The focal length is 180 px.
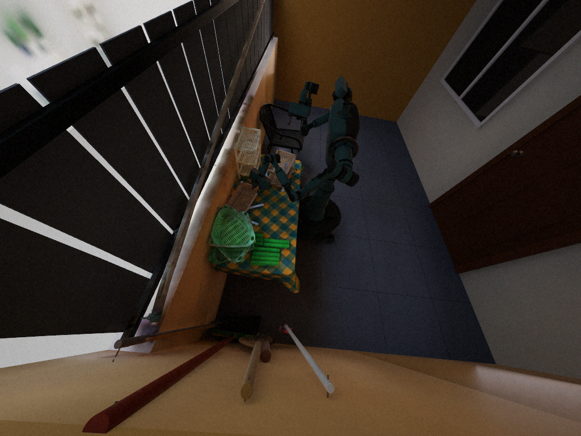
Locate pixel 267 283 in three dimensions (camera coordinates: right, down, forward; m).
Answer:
(-0.226, 0.639, 1.722)

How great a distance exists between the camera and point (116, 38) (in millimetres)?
471

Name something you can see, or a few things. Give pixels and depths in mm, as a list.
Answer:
- green corner basket (232, 211): 1164 mm
- brown broom (251, 370): 428 mm
- red mop handle (156, 386): 330 mm

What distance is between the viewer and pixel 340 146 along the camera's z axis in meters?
0.968

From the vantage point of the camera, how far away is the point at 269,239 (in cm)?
124.8

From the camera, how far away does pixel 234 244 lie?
1099 millimetres

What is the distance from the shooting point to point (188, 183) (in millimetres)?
930

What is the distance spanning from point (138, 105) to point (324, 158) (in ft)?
8.267

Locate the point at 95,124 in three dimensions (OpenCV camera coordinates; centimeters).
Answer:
(-50.1, -23.9, 44.9)

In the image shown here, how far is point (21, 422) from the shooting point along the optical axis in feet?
0.744

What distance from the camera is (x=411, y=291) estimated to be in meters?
1.866

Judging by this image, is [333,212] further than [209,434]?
Yes

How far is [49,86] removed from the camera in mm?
356

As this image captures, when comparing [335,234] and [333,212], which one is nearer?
[333,212]

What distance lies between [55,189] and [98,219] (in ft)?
0.407

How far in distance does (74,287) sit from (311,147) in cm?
292.5

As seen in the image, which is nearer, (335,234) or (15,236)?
(15,236)

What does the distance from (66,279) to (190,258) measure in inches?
18.39
